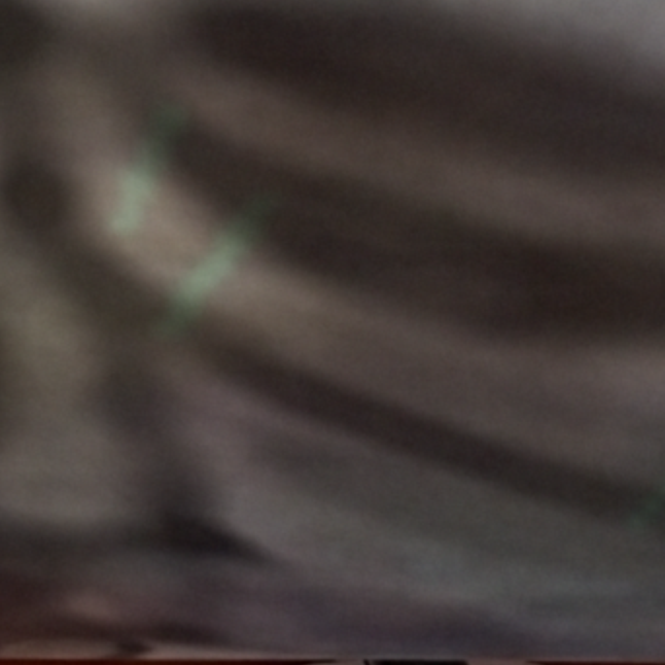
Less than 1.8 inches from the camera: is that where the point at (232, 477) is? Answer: No.
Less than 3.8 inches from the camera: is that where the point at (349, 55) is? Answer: Yes.
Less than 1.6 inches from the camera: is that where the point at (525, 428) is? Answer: No.
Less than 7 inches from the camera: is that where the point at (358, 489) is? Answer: Yes.
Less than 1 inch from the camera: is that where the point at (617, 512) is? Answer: No.
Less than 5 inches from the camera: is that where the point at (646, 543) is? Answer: Yes.
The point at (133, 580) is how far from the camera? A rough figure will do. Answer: 3 inches.
